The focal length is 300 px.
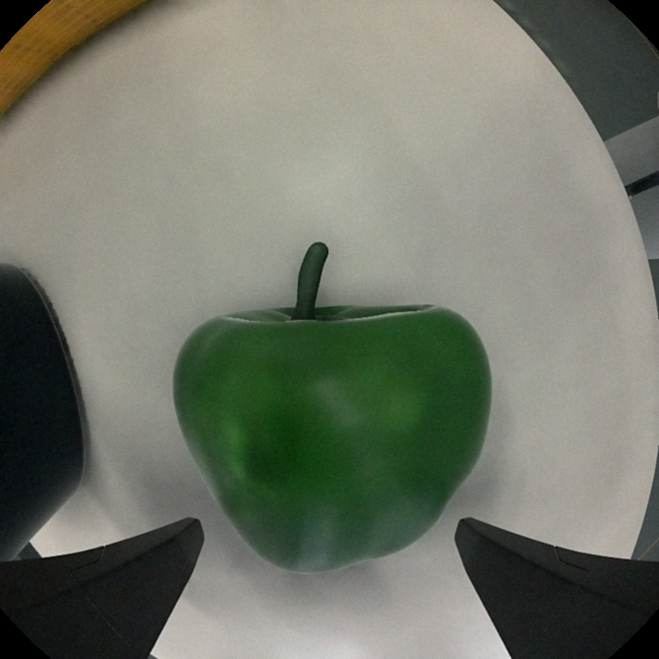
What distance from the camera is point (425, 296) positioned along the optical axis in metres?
0.105

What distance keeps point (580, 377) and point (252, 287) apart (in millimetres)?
156

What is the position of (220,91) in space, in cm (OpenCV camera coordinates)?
(-4.8, -10.5, 9.5)

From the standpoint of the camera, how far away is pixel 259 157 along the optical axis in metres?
0.100

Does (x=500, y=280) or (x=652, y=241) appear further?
(x=652, y=241)

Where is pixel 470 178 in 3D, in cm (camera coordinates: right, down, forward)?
(5.6, -6.0, 9.9)

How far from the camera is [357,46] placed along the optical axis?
0.300 ft

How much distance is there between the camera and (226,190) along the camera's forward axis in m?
0.102

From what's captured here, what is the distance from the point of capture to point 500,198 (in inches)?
3.92

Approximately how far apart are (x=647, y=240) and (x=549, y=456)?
346mm

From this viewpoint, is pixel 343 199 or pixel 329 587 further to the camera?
pixel 329 587

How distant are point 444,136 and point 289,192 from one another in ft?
0.222

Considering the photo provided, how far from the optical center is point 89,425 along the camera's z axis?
0.381 ft

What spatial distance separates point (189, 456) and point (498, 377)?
0.456 feet

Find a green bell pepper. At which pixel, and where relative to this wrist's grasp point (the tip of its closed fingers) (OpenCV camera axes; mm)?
(335, 477), offset (1, -40, -31)

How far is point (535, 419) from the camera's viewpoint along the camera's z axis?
11.1 cm

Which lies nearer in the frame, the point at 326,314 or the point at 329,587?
the point at 326,314

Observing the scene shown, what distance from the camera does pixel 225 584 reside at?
0.419 ft
